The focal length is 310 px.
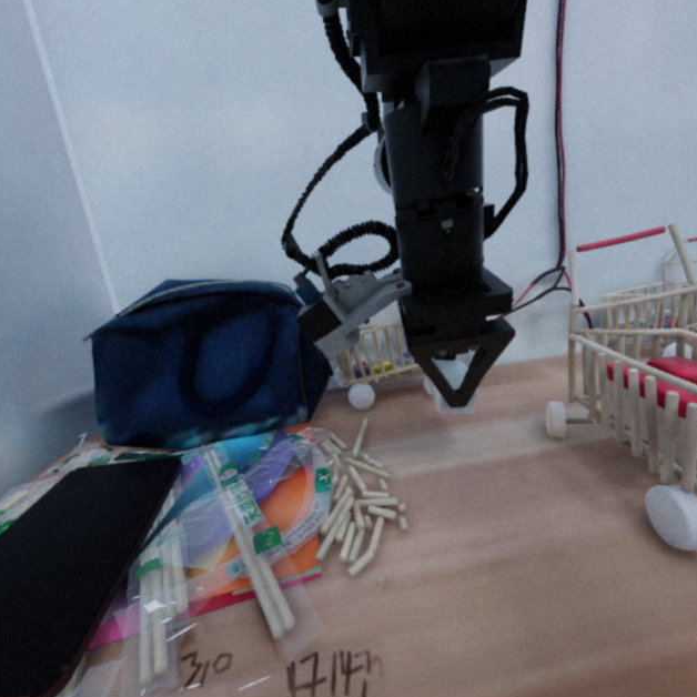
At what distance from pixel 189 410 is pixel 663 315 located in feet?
1.934

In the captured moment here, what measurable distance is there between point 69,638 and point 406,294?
0.246 m

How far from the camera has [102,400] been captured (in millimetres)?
303

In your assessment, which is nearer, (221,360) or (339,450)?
(339,450)

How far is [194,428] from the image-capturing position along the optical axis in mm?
309

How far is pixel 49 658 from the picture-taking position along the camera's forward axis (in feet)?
0.428

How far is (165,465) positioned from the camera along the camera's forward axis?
0.876ft

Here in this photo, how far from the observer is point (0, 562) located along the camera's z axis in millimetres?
184

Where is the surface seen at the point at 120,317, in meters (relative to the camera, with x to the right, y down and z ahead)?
(-0.227, -0.030, 0.306)

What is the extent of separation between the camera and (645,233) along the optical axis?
243 millimetres

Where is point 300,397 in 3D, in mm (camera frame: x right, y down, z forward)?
(-52, 54, 330)

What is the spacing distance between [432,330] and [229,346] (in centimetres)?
22.3

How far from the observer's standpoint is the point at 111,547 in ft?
0.609

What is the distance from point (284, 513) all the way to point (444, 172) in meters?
0.239

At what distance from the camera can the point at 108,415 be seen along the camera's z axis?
304 mm

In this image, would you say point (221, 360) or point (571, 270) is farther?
point (221, 360)

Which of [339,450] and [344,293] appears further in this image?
[339,450]

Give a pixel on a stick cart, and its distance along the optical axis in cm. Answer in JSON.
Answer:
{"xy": [688, 518], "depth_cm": 15.3}

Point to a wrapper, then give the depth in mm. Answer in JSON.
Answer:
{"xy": [233, 571], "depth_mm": 170}
